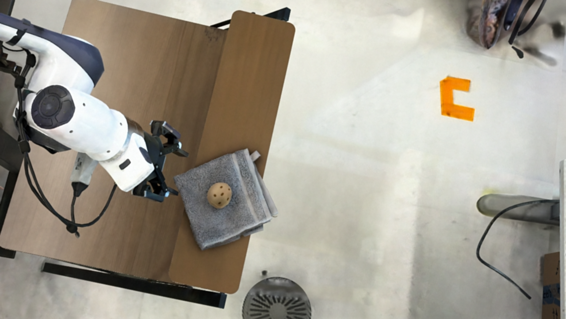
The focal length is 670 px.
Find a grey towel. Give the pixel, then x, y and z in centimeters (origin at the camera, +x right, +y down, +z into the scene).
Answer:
(251, 193), at (-6.8, 7.3, 143.5)

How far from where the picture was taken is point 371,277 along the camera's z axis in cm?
228.3

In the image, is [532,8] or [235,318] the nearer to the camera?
[235,318]

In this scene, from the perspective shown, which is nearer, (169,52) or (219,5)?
(169,52)

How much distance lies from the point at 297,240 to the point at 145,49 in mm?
930

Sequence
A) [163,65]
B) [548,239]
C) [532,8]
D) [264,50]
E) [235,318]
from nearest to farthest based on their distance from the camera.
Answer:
1. [264,50]
2. [163,65]
3. [235,318]
4. [548,239]
5. [532,8]

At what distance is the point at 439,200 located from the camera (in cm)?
236.6

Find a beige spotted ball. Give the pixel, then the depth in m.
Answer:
(222,192), 1.383 m

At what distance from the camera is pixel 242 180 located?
1436mm

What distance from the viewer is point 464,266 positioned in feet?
7.628

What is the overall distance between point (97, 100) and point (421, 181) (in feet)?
5.096

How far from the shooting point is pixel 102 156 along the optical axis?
1070mm

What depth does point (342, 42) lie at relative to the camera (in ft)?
8.050

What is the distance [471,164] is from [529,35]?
1.861 ft

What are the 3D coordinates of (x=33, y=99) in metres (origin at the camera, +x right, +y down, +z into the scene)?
(-0.372, -0.089, 1.001)

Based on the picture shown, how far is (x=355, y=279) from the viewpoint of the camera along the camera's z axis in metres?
2.276

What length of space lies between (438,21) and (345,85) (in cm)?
44.6

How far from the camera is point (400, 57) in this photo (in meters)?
2.465

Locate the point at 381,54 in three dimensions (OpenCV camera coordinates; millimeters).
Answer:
(361, -384, 2459)
